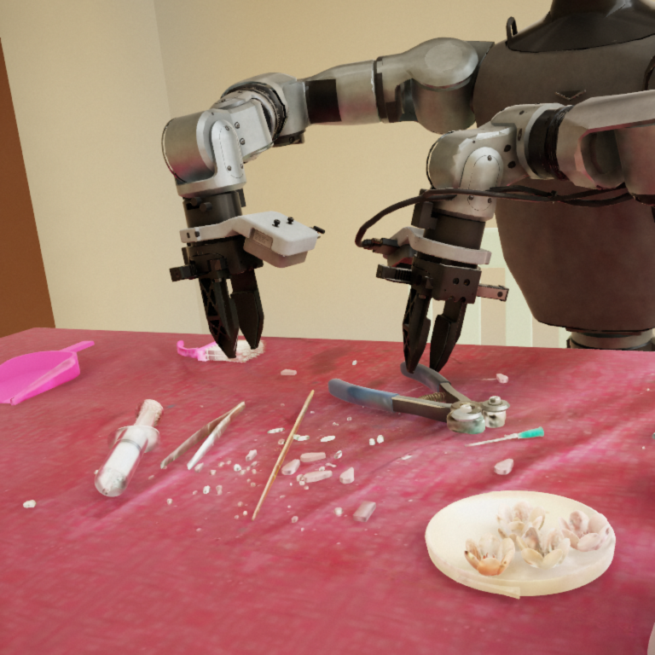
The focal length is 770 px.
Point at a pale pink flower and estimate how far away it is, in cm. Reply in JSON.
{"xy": [534, 517], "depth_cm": 40.7}
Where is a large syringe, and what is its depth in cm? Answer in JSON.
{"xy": [109, 483], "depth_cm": 50.6}
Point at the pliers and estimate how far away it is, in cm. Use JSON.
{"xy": [473, 416], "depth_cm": 53.8}
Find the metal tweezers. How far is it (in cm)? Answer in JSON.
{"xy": [217, 423], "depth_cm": 62.6}
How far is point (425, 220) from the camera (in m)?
0.627
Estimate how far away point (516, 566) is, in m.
0.380
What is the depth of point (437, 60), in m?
0.760
